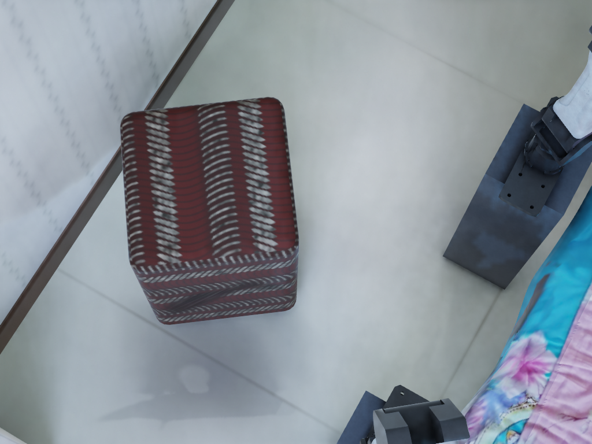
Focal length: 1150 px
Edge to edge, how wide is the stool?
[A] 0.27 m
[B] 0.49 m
A
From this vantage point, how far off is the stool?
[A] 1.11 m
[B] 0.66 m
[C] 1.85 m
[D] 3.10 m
C
